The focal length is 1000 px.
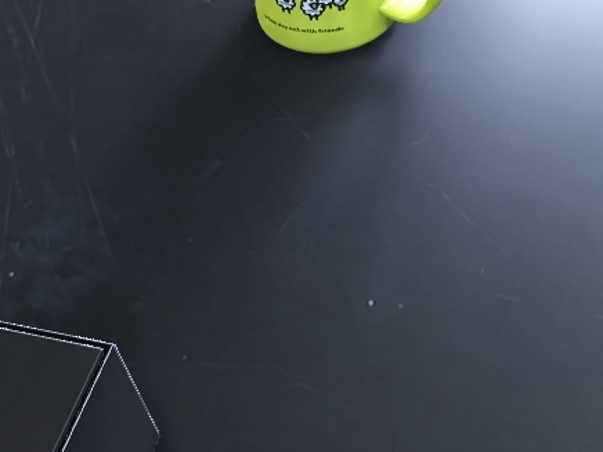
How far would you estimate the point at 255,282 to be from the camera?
0.458 meters

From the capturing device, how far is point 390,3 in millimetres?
536

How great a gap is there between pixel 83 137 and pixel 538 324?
258 mm

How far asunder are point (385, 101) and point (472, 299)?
131 mm

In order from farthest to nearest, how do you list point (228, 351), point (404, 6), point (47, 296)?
point (404, 6) → point (47, 296) → point (228, 351)

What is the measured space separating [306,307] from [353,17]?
172 mm

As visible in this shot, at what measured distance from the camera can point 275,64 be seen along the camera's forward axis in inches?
21.65

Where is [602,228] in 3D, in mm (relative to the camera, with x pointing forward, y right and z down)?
(452, 135, 1)

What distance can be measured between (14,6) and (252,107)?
191 mm

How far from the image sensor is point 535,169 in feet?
1.569

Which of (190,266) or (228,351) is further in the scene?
(190,266)

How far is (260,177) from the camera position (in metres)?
0.498

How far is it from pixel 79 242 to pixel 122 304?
0.154 ft

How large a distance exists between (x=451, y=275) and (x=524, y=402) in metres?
0.068

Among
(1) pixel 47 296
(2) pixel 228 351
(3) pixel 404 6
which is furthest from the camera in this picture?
(3) pixel 404 6

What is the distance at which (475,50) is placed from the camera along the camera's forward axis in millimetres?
536

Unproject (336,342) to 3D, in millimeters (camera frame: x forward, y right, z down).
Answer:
(433, 15, 50)

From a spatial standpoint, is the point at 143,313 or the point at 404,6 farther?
the point at 404,6

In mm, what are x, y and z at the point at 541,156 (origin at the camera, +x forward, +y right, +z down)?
(483, 116, -33)

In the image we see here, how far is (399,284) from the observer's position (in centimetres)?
44.8

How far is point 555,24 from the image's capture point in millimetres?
540

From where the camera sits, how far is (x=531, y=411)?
0.402 metres
